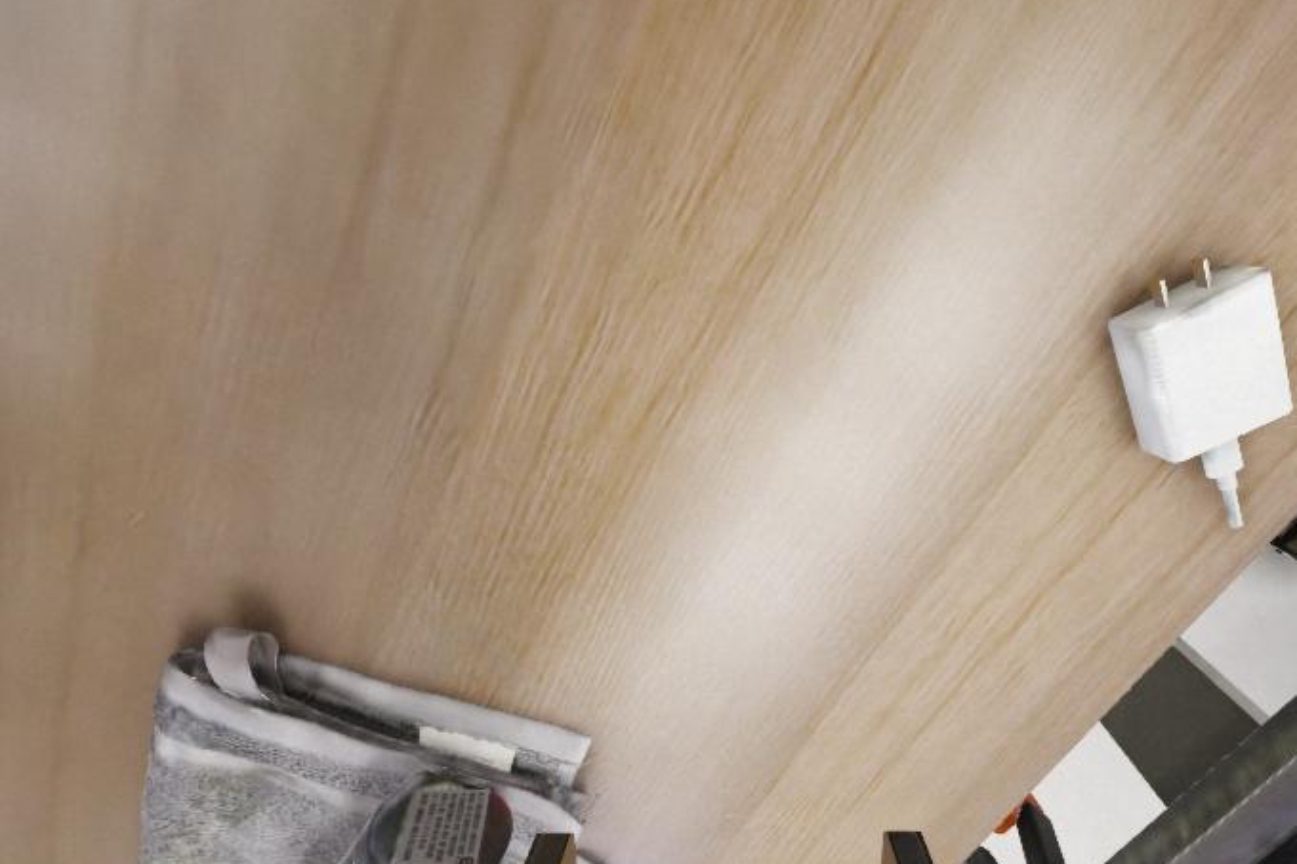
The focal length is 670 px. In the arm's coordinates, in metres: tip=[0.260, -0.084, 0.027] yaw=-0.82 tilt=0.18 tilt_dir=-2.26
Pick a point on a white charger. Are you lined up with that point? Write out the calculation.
White charger: pixel (1187, 357)
Where the gripper would land: (723, 580)
Gap right in the picture ≈ 0.140 m
Gap up in the picture ≈ 0.088 m
Picture right, in the arm's axes = (cos(yaw), sin(yaw)) = (cos(-0.82), sin(-0.82)) = (0.682, -0.731)
Picture up, in the arm's axes = (-sin(yaw), cos(yaw)) = (0.731, 0.682)
Move = gap right × picture right + gap up × picture up = 0.140 × (0.682, -0.731) + 0.088 × (0.731, 0.682) = (0.160, -0.042) m
New position = tip + move = (0.260, -0.084) + (0.160, -0.042) = (0.420, -0.126) m
Distance to move = √(0.160² + (-0.042)²) = 0.165 m
Lined up (within 0.02 m)? 0.165 ≥ 0.02, so no
